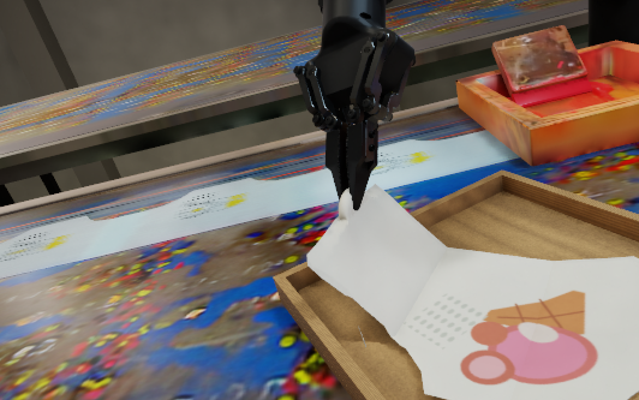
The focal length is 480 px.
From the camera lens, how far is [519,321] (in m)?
0.29

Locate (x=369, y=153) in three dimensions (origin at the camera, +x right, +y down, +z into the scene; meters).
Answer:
(0.035, -0.033, 0.337)

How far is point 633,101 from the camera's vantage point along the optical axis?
1.563ft

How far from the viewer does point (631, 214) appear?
1.116ft

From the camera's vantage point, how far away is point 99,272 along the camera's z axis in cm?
52.4

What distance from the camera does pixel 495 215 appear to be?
0.41 m

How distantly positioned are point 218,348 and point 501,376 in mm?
203

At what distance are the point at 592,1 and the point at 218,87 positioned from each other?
3.262ft

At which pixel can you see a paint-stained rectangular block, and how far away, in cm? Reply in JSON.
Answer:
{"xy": [550, 69], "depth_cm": 65.8}

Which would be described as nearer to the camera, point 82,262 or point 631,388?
point 631,388

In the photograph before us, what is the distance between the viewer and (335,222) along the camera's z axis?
332 millimetres

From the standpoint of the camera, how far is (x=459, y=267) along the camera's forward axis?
35.5cm

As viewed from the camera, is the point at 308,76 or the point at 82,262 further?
the point at 82,262

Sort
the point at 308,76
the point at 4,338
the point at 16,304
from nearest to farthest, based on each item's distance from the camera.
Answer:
the point at 308,76 → the point at 4,338 → the point at 16,304

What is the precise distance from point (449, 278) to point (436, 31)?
121.3 cm

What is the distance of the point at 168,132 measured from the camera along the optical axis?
4.276 ft

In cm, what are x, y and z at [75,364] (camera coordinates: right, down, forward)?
(-19.5, 13.1, 38.6)

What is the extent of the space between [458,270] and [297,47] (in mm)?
1620
